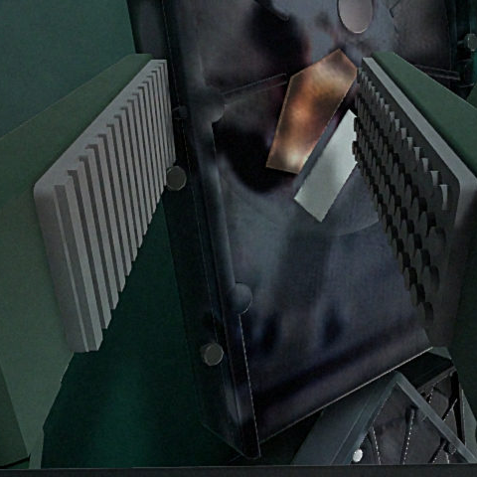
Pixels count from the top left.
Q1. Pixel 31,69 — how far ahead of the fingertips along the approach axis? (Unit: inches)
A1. 2.4

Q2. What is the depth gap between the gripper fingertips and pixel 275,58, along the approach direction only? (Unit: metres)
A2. 0.015

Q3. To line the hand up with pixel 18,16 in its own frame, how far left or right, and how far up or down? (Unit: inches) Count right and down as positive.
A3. (-3.0, -0.4)

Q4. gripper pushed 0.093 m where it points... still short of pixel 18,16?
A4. no

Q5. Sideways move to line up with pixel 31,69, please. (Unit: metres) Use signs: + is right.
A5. -0.073

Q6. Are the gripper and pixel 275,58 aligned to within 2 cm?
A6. yes

